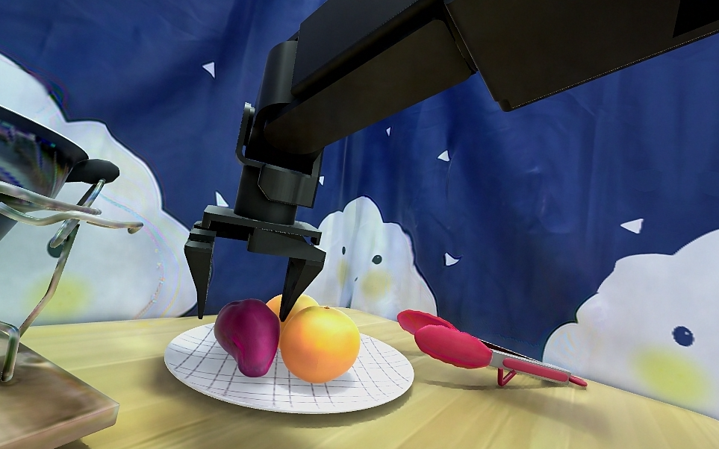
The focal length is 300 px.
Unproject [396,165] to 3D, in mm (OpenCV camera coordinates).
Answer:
(83, -130, 654)

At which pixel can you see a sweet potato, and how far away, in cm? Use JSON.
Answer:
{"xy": [248, 321], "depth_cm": 27.1}

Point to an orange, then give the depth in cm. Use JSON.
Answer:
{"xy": [318, 349], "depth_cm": 25.0}

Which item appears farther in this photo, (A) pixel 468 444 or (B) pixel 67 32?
(B) pixel 67 32

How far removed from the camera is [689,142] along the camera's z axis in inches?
15.51

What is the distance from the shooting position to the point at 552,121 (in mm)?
467

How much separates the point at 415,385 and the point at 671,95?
534 mm

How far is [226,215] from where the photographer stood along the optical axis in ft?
0.822

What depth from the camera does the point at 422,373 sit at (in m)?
0.344

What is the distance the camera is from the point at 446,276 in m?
0.553

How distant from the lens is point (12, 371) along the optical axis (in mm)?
165

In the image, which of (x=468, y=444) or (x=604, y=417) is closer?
(x=468, y=444)

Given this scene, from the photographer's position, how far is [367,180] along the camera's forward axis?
72.1cm

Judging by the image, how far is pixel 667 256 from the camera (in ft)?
1.264

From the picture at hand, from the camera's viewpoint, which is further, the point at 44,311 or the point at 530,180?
the point at 530,180

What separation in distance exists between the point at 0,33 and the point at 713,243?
0.838 metres

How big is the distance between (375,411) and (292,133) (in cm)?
23.0

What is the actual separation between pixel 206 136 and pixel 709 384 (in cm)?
74.2

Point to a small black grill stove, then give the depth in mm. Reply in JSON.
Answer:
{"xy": [48, 163], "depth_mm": 152}

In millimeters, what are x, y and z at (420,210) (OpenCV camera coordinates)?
(126, -29, 607)
